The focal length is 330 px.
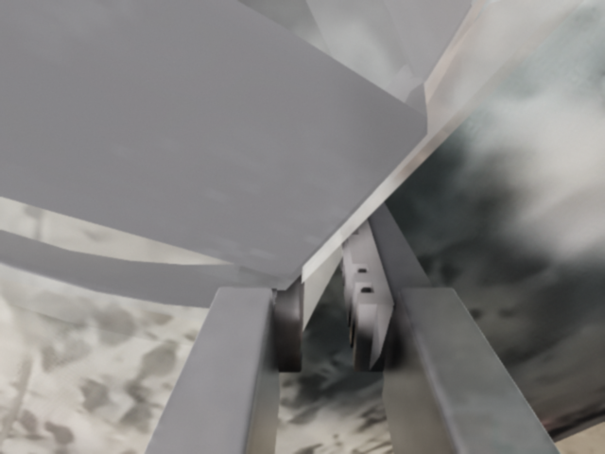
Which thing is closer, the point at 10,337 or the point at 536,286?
the point at 536,286

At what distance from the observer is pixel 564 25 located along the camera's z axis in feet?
0.268

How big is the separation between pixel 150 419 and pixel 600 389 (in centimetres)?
21.1

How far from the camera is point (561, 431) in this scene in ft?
0.509

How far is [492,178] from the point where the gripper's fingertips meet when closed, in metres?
0.058

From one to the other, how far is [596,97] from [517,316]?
7.8cm

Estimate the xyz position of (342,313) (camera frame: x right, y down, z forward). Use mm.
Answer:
(16, 34, 131)

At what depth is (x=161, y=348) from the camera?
14.8 centimetres

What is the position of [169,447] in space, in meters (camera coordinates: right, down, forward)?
(-0.009, 0.015, 0.022)

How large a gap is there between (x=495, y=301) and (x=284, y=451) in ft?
0.449

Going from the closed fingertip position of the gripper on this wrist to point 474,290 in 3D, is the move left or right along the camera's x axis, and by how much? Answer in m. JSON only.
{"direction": "right", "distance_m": 0.058}

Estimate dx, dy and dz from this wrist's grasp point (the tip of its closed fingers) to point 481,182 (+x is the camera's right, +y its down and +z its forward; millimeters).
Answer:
(50, -7, 23)

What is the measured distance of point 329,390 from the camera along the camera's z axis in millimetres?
153

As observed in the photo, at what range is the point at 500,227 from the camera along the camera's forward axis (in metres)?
0.109

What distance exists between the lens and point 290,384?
15.3 cm

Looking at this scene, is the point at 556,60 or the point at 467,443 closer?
the point at 467,443

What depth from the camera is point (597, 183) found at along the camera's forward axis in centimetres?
9.9

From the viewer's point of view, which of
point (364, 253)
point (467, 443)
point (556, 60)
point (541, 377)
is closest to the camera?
point (467, 443)

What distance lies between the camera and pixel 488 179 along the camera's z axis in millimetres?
101

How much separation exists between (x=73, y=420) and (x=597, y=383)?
0.833ft

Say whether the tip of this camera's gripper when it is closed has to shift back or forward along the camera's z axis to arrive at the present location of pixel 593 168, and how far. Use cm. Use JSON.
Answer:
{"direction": "forward", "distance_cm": 1.8}

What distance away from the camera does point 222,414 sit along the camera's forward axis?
24 millimetres

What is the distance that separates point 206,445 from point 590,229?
131 millimetres

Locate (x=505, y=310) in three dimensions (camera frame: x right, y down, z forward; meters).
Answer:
(0.076, 0.031, 0.124)

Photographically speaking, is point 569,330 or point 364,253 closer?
point 364,253

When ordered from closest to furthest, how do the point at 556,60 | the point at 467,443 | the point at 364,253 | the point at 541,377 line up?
the point at 467,443 < the point at 364,253 < the point at 556,60 < the point at 541,377
